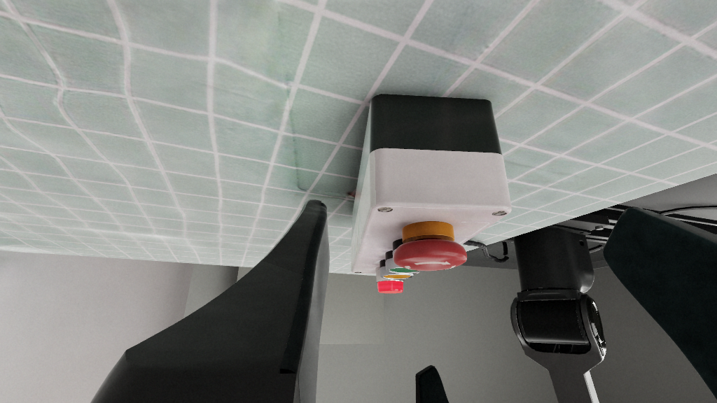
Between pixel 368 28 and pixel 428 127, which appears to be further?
pixel 428 127

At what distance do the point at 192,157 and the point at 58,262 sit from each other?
79.5cm

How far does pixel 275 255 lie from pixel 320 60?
109 mm

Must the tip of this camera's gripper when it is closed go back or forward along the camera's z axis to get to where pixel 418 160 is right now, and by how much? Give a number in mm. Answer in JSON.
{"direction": "forward", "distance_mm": 41}

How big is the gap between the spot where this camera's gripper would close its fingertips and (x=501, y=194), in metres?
0.047

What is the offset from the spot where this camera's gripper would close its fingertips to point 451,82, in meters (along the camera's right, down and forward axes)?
(0.007, -0.067, 0.049)

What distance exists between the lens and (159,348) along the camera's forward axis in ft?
0.131

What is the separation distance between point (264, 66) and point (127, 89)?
7.7 centimetres

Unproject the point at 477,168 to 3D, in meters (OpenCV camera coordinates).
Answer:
(0.056, -0.016, 0.152)

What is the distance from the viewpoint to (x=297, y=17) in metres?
0.127

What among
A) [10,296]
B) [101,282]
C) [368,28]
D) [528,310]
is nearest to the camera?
[368,28]

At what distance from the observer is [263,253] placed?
0.530 meters

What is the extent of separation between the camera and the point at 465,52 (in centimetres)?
14.2

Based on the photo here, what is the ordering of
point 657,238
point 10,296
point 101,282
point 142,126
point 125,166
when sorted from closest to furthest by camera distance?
1. point 657,238
2. point 142,126
3. point 125,166
4. point 10,296
5. point 101,282

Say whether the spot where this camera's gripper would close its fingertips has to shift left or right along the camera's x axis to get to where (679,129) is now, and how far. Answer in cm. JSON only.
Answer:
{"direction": "right", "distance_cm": 15.4}

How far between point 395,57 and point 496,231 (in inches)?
12.49

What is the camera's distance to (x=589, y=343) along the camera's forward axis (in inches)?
15.63

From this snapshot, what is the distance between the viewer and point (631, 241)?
0.347ft

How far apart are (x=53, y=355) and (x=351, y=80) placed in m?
1.067

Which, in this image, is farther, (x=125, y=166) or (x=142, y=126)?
(x=125, y=166)

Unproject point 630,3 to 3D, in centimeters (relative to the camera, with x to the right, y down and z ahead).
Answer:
(10.1, -7.4, 12.0)

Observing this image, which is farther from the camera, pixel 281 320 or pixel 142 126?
pixel 142 126

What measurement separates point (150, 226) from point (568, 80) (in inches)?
17.10

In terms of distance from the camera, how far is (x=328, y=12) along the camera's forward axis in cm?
12.5

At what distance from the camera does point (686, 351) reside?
91 mm

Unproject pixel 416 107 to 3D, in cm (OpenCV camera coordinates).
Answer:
(3.0, -4.8, 16.4)

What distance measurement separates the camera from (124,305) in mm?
1272
